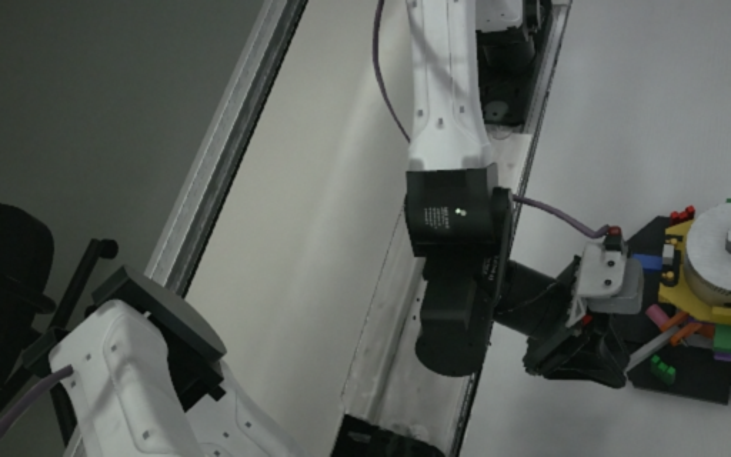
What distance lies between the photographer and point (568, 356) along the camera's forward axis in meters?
0.652

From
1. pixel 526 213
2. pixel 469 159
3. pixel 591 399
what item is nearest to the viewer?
pixel 469 159

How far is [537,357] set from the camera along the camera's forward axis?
26.30 inches

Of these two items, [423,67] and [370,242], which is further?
[370,242]

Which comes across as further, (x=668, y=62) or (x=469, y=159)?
(x=668, y=62)

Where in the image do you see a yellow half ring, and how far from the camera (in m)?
(697, 309), 0.689 m

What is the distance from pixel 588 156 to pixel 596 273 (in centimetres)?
37.5

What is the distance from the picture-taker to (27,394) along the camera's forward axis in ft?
1.378

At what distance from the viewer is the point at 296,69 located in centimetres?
113.7

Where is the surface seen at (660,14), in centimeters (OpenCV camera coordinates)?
(38.7, -28.0, 97.9)

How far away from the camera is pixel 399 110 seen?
1.040 metres

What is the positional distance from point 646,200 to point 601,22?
0.275 m

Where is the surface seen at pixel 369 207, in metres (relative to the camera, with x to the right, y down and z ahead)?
(0.005, -0.027, 0.987)

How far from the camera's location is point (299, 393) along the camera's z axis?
90.3cm

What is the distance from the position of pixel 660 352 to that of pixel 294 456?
1.354 ft

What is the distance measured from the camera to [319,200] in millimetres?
1017

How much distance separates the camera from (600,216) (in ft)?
2.913

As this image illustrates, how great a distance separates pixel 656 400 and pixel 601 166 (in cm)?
28.9
